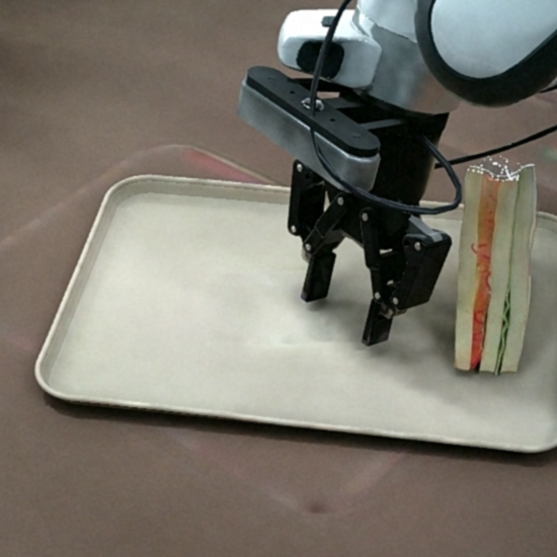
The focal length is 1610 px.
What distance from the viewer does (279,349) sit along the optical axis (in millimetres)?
1170

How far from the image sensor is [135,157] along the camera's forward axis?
1.37 m

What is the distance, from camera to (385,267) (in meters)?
1.13

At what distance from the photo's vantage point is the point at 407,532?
1.04m

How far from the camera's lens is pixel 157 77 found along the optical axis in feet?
4.81

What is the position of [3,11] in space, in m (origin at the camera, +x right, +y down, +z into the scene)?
(-0.267, -0.259, 1.561)

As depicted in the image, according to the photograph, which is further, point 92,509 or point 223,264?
point 223,264

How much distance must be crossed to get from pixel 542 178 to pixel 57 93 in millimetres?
440

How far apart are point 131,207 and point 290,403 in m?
0.27

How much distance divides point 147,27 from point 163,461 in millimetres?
575

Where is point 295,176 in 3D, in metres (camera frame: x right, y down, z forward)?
(0.012, -0.074, 1.174)

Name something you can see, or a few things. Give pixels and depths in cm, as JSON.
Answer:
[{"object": "sandwich", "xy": [485, 302], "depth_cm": 114.4}]

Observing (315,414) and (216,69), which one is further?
(216,69)

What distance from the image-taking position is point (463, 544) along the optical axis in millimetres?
1029

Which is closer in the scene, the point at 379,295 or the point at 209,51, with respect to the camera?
the point at 379,295

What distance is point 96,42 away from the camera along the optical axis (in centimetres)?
151.4

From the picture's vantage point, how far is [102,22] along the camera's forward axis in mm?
1542

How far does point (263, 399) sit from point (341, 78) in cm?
23.4
